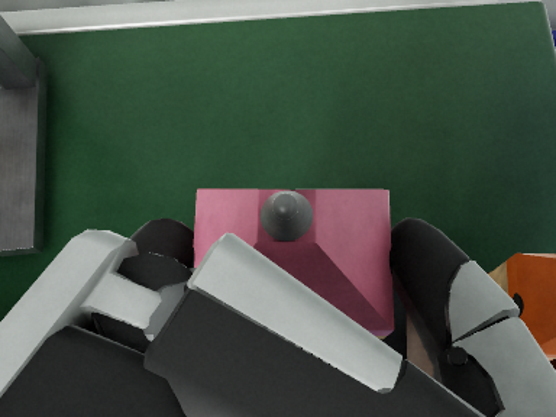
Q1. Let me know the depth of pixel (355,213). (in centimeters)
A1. 11.8 cm

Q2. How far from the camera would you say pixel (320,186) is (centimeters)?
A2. 40.6 cm

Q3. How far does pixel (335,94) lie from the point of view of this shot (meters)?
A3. 0.426 m

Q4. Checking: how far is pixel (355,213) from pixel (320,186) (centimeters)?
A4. 28.9 cm

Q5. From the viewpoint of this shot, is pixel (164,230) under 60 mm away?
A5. No

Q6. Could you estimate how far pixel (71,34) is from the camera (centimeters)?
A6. 45.0 cm

